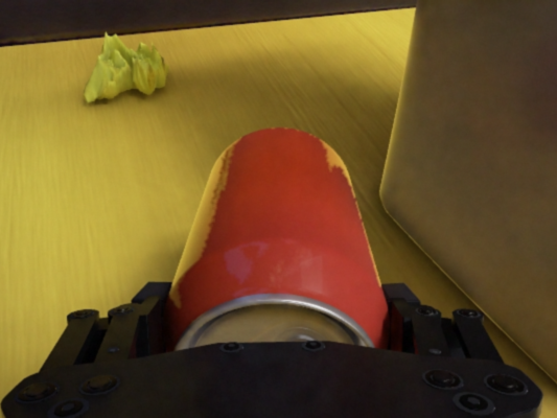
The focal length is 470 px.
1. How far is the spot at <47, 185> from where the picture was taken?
31.3 cm.
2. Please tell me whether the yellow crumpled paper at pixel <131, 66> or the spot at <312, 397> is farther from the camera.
The yellow crumpled paper at pixel <131, 66>.
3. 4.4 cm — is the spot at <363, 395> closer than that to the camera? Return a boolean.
False
